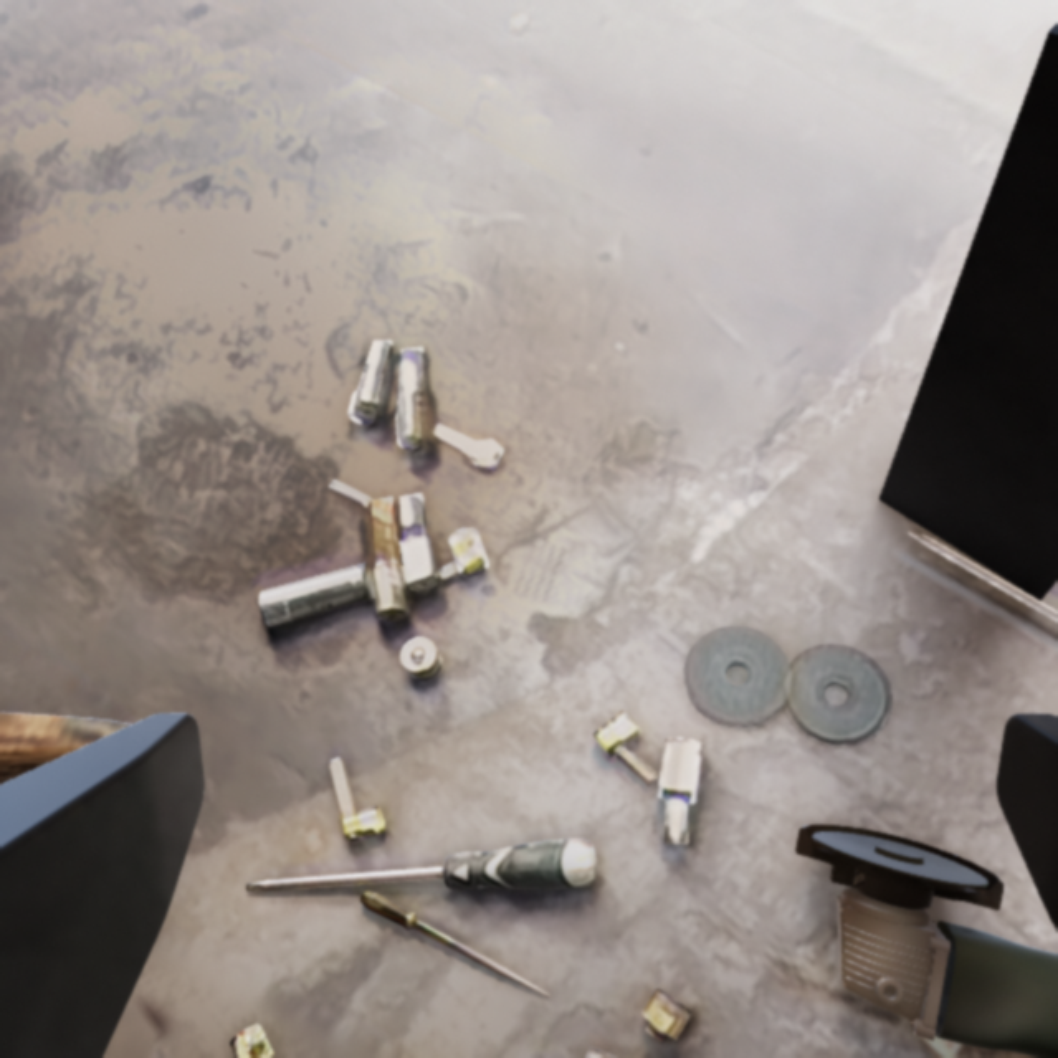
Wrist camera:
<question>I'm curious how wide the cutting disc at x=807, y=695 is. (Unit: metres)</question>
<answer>Roughly 0.073 m</answer>
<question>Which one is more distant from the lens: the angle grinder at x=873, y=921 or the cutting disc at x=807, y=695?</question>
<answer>The cutting disc</answer>
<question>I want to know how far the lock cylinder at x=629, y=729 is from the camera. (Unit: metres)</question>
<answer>Roughly 0.743 m</answer>
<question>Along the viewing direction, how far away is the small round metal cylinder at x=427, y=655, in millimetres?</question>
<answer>Roughly 793 mm</answer>
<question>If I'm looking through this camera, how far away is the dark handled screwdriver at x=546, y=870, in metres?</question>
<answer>Roughly 0.694 m</answer>
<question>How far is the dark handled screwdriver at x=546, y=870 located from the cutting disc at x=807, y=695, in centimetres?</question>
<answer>Roughly 23.1 cm</answer>
